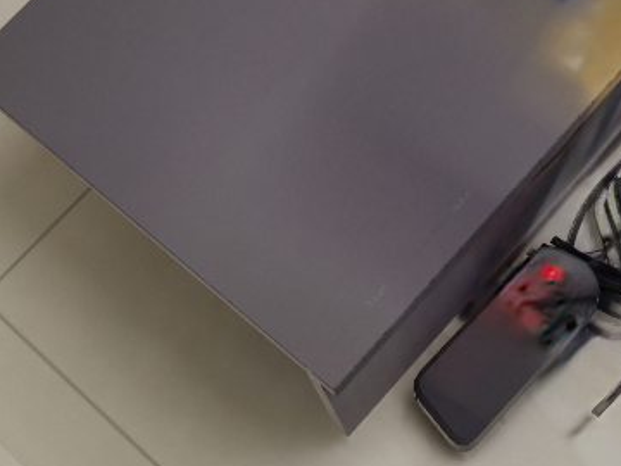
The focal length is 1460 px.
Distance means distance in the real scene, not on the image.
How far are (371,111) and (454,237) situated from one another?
0.13 m

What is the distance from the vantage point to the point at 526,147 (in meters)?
1.13

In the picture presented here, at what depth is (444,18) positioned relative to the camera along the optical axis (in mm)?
1188

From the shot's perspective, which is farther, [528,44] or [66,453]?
[66,453]

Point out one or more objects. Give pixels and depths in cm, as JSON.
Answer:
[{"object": "power strip", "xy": [559, 308], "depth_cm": 123.7}]

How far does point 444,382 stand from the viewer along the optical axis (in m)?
1.23

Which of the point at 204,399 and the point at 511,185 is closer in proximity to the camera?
the point at 511,185

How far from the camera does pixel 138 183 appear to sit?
1.17 meters

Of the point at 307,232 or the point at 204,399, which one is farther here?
the point at 204,399

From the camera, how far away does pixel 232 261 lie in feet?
3.73

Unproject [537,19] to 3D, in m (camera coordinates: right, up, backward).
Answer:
(0.182, 0.171, -1.174)

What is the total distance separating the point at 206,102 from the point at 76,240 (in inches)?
10.11

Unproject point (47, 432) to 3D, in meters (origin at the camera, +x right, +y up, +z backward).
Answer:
(-0.235, -0.178, -1.315)

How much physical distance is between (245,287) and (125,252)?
0.889 ft

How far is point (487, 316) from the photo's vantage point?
124.6 centimetres

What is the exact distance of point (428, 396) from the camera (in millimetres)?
1229

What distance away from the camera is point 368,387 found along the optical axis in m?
1.21

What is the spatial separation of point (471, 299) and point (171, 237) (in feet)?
0.96
